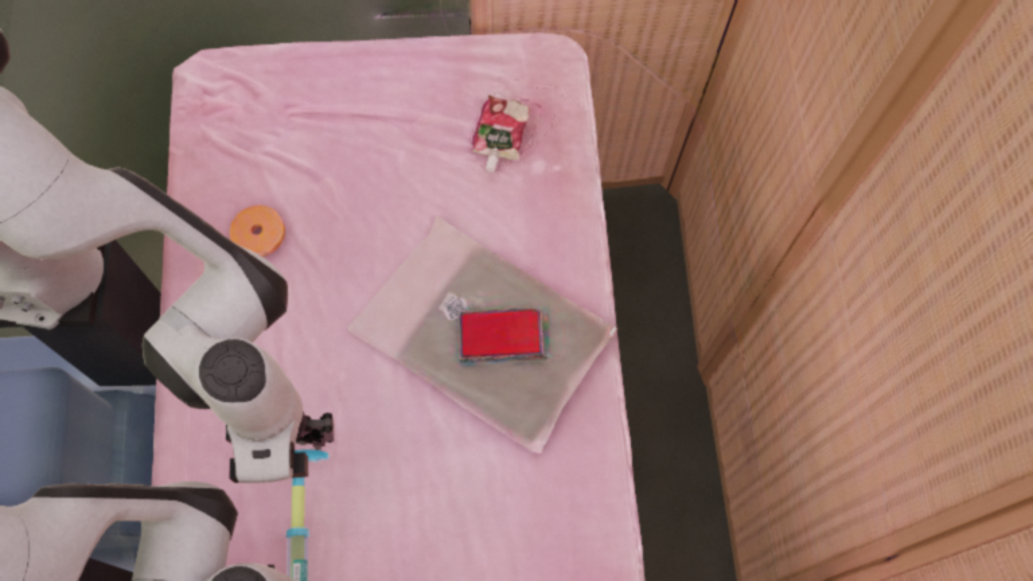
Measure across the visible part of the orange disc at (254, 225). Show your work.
Actual size ~ 9.0 cm
Opposite edges: (235, 216), (283, 240)
Size in pixels = sqrt((283 - 235)**2 + (240 - 216)**2) = 54 px
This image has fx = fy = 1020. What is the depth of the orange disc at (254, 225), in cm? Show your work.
Distance = focal length * actual size / size in pixels = 1020 * 9.0 / 54 = 170.0 cm
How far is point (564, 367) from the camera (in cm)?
156.7
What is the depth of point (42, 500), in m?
0.965
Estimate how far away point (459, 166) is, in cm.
171.2
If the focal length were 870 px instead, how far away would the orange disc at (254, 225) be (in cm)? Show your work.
Distance = focal length * actual size / size in pixels = 870 * 9.0 / 54 = 145.0 cm
